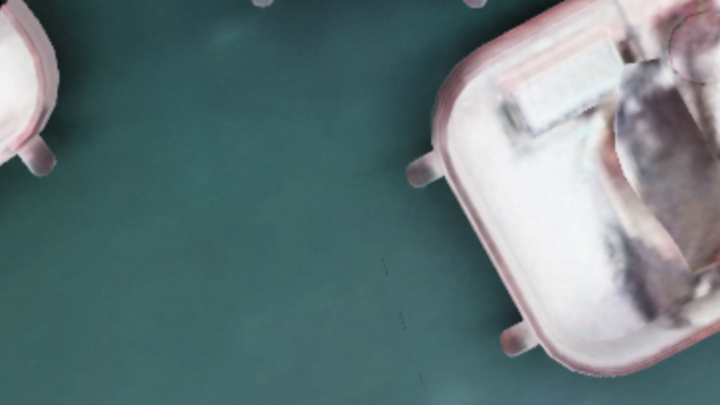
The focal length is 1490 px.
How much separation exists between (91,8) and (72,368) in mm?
41

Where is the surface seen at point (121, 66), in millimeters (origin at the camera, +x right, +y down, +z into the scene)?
(-26, -15, 161)

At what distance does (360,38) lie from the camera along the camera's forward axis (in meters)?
0.16

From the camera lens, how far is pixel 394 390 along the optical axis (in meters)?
0.17

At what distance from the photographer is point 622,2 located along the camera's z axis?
0.513ft

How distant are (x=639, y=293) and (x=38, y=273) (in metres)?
0.07

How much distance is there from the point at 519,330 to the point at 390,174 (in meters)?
0.02

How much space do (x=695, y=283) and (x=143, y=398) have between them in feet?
0.21

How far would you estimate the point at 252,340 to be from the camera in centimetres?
17.0

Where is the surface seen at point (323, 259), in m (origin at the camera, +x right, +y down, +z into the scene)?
(-0.004, 0.006, 0.168)

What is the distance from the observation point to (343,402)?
0.17 m

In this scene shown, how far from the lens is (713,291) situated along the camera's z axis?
16.6cm

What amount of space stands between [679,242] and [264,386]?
50 millimetres

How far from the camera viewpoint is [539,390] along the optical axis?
0.565 feet

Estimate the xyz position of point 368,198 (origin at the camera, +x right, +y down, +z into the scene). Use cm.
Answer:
(0.1, 0.0, 16.6)

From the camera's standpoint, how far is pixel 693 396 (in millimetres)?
173

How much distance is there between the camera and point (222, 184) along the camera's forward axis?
0.542ft
